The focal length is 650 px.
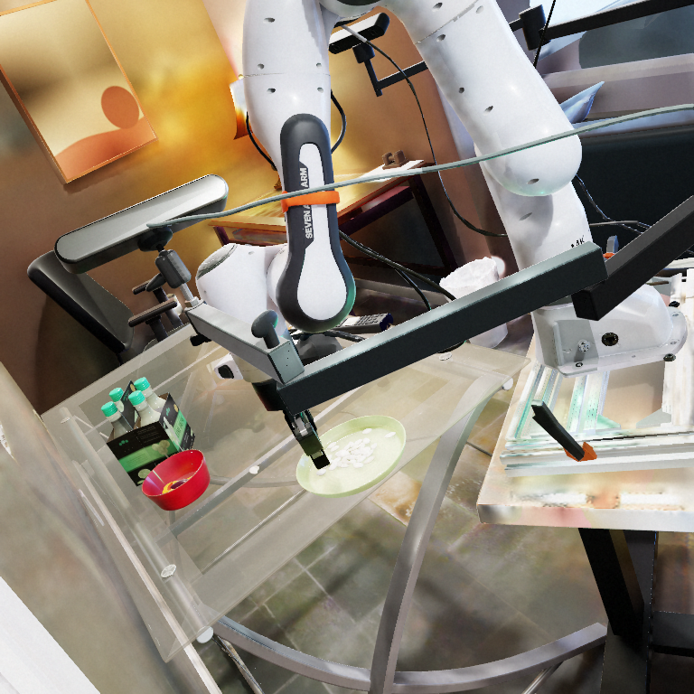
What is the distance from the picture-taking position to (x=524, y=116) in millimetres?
799

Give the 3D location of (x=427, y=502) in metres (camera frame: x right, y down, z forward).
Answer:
(0.131, 0.252, 1.051)

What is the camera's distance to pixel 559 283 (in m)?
0.443

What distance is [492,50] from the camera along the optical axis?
2.638 feet

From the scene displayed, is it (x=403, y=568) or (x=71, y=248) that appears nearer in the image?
(x=71, y=248)

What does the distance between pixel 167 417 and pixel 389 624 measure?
1.803ft

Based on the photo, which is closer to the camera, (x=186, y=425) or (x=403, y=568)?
(x=403, y=568)

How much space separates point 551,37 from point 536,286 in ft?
3.401

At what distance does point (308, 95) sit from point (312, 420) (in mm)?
447

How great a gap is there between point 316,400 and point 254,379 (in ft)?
1.455

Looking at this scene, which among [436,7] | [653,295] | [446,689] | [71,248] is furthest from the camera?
[446,689]

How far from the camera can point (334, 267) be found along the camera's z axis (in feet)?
2.604

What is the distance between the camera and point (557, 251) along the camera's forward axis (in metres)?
0.915

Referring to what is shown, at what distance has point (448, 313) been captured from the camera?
0.447 m

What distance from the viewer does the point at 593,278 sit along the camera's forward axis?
0.444m

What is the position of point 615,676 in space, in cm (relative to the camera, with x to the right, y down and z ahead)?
(51.4, 63.0, 124.1)

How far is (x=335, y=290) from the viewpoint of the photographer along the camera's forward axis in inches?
31.25
